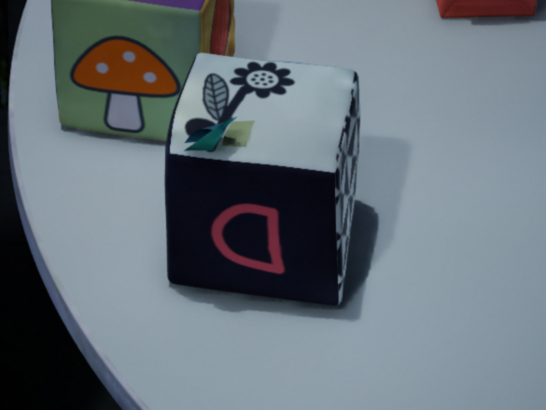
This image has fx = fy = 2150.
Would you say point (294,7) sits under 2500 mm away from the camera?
Yes.
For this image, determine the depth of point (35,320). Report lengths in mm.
2104 mm.
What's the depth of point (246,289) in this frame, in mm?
993 mm.
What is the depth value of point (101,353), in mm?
968 mm.
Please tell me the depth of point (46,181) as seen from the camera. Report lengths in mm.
1067 mm.
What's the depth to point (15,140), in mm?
1094 mm.
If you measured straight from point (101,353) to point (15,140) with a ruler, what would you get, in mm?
169 mm.
